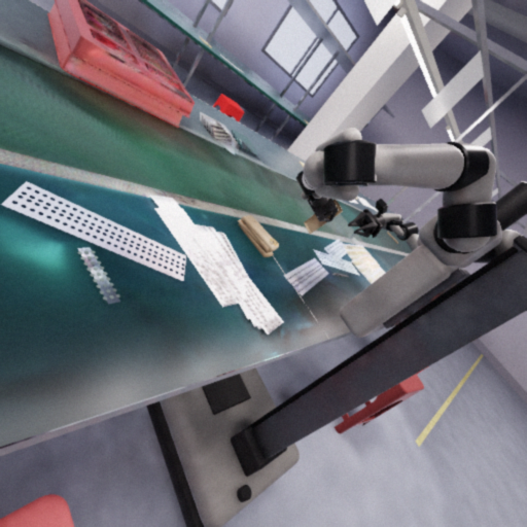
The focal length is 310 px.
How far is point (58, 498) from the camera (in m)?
0.497
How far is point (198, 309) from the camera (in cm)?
58.0
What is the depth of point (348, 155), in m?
0.481
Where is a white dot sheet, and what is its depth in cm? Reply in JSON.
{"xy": [120, 238], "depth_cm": 57.3}
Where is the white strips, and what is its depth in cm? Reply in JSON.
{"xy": [188, 226], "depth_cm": 74.2}
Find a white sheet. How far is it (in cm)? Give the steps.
Pixel: (310, 271)
Opposite edges: (299, 266), (314, 284)
Size in the image = sqrt((314 - 299)^2 + (284 - 266)^2) = 23 px
Actual size: about 7.6 cm
Depth = focal length * actual size / size in the image = 310 * 7.6 / 23 = 102.4 cm
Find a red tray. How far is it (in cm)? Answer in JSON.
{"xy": [157, 110], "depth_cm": 108.1}
